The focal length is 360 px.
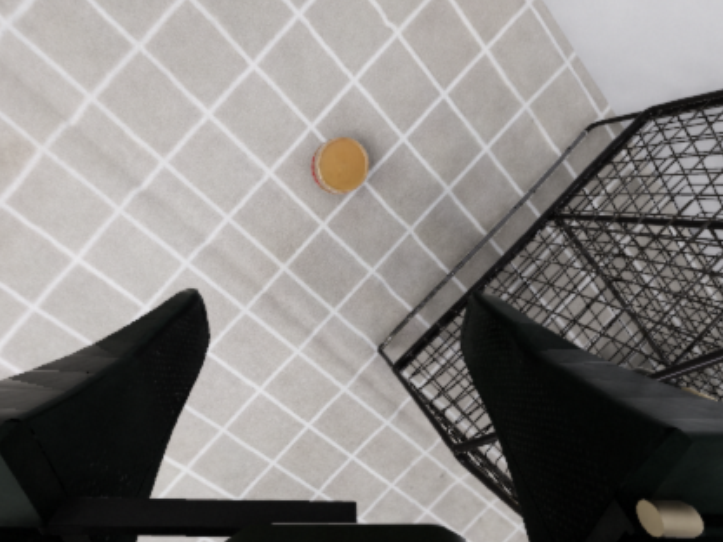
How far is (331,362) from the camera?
0.261 metres

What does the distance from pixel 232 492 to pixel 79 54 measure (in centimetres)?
29.7

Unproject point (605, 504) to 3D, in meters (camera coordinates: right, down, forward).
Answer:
(0.040, 0.039, 0.063)

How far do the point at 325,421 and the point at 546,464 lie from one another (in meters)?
0.216

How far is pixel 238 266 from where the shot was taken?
230 millimetres

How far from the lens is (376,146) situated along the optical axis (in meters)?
0.240

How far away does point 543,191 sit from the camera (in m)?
0.282

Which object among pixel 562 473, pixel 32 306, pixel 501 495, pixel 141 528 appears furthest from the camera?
pixel 32 306

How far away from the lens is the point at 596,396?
0.066 m

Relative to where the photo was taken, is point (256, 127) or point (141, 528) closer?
point (141, 528)

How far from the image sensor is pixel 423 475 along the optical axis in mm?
306

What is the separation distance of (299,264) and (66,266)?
0.139 metres

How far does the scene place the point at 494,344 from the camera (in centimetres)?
10.3

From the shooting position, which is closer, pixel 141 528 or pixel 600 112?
pixel 141 528

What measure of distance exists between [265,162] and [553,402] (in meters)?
0.200

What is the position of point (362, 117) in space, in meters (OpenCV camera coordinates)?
(-0.001, -0.098, 0.234)

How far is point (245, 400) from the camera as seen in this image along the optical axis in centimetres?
25.0
